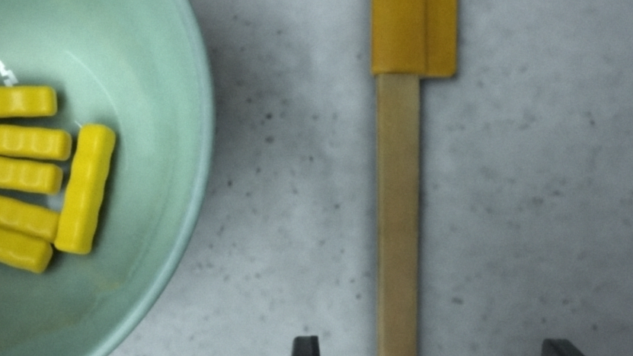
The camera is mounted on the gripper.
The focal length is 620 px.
Kindly provide the distance between the spatula near (417,45) and the point at (119,211). Report lengths in millimetres. Number only.
135
Give me the range from the camera to the point at (519,31). Report lengths in millimetres. Number only.
260
What depth would a depth sensor at the camera report for the point at (497,64), in millimetres? Number only.
258
Tell me how far into the scene the point at (119,211) sits, measured from the camera. Report lengths in millimetres. Number only.
238
What distance separates the spatula near (417,45) from the camera, in millimetres? Number only.
249
Distance of the point at (382,347) from the lens, in millimetres? Number only.
236
distance the point at (357,252) and the point at (45,2)
Report lengths in millimetres. Number only.
154
